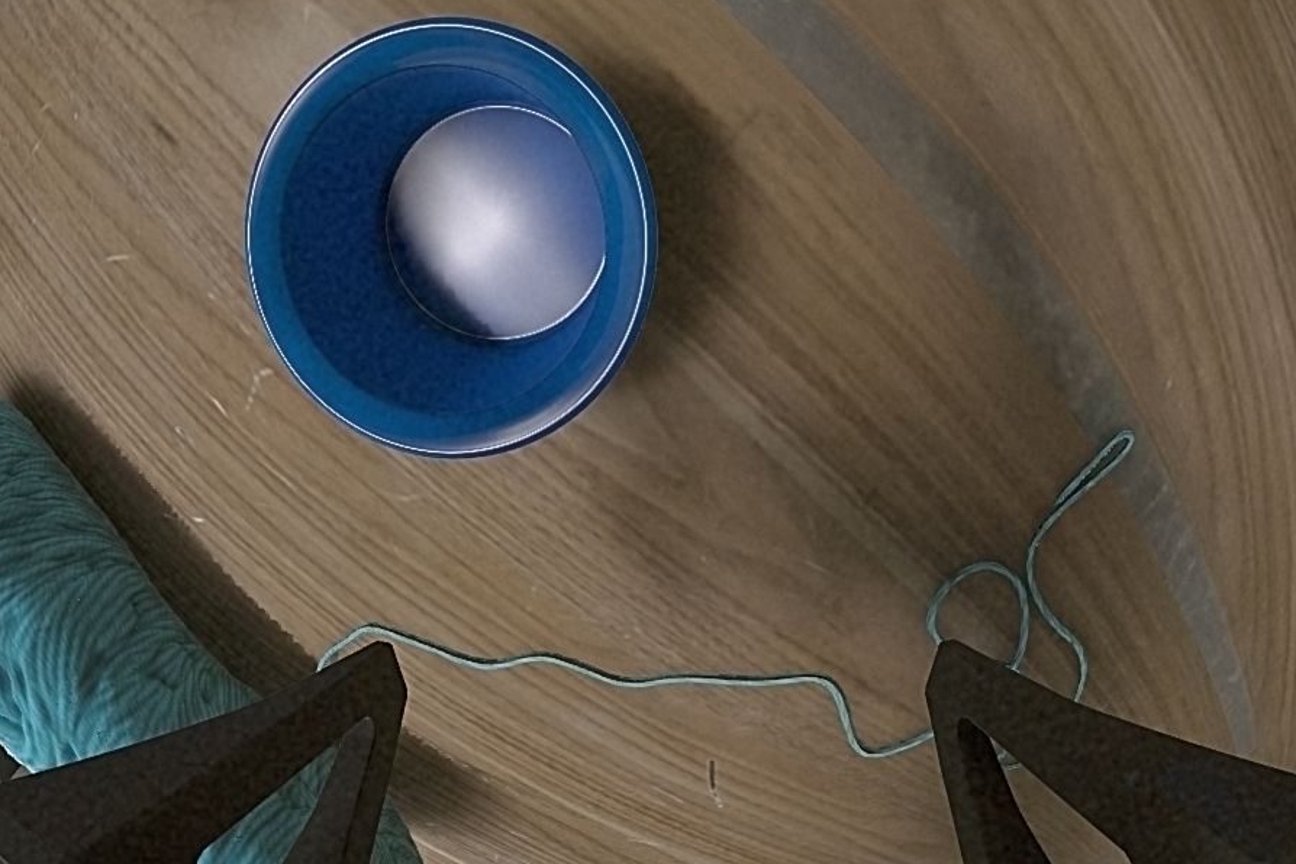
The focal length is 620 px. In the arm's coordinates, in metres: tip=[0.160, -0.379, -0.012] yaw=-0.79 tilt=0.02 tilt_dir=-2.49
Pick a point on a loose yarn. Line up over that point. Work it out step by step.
Loose yarn: pixel (584, 670)
Spot straight below the gripper: (667, 488)
Offset right in the picture ~ -0.028 m
Offset up in the picture ~ -0.069 m
Picture right, in the arm's axes = (cos(yaw), sin(yaw)) = (cos(-0.79), sin(-0.79)) = (0.704, -0.710)
Picture up, in the arm's axes = (-sin(yaw), cos(yaw)) = (0.710, 0.704)
Move = offset right * picture right + offset up * picture up = -0.028 * (0.704, -0.710) + (-0.069) * (0.710, 0.704) = (-0.069, -0.029) m
Goal = tip + move = (0.160, -0.379) + (-0.069, -0.029) = (0.091, -0.408) m
Length of the move = sqrt((-0.069)**2 + (-0.029)**2) = 0.075 m
Lined up before the move (within 0.02 m)? 0.075 >= 0.02, so no
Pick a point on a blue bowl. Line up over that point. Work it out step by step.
Blue bowl: pixel (413, 157)
Spot straight below the gripper: (667, 488)
Offset right in the picture ~ -0.061 m
Offset up in the picture ~ 0.090 m
Picture right, in the arm's axes = (cos(yaw), sin(yaw)) = (cos(-0.79), sin(-0.79)) = (0.704, -0.710)
Picture up, in the arm's axes = (-sin(yaw), cos(yaw)) = (0.710, 0.704)
Move = offset right * picture right + offset up * picture up = -0.061 * (0.704, -0.710) + 0.090 * (0.710, 0.704) = (0.021, 0.107) m
Goal = tip + move = (0.160, -0.379) + (0.021, 0.107) = (0.181, -0.272) m
Length of the move = sqrt(0.021**2 + 0.107**2) = 0.109 m
Lined up before the move (within 0.02 m)? 0.109 >= 0.02, so no
